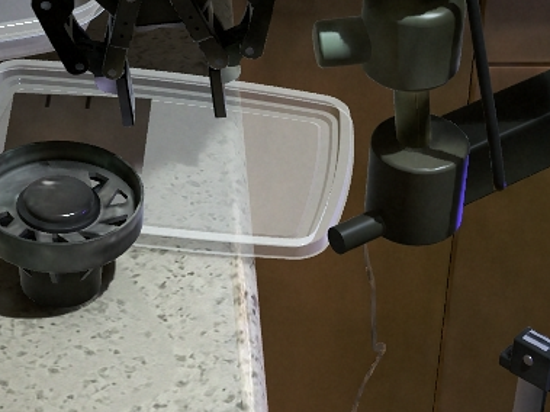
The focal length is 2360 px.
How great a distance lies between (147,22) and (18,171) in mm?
112

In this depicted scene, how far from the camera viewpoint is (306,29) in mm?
1693

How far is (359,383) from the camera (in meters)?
1.92

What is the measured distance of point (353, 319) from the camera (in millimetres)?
1872

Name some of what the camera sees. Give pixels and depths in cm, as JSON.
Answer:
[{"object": "dark round slotted disc", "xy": [60, 237], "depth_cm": 129.0}]

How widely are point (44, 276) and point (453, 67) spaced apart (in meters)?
0.57

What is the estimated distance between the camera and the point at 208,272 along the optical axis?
1.35 metres

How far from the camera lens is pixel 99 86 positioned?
1.37 metres

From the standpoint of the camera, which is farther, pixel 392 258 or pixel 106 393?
pixel 392 258

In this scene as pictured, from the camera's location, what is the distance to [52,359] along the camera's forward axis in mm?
1292

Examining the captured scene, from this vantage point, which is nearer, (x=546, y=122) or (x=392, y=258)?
(x=546, y=122)

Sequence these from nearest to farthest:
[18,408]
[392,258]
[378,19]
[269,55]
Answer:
[378,19] → [18,408] → [269,55] → [392,258]

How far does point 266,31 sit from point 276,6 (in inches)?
13.52

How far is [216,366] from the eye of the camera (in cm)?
129.3

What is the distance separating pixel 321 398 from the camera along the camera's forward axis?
6.313 ft

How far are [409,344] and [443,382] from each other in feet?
0.17

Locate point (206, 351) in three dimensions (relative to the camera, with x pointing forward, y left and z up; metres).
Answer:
(1.302, 0.038, -0.081)

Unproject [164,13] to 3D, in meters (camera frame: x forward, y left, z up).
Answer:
(1.330, 0.062, 0.108)
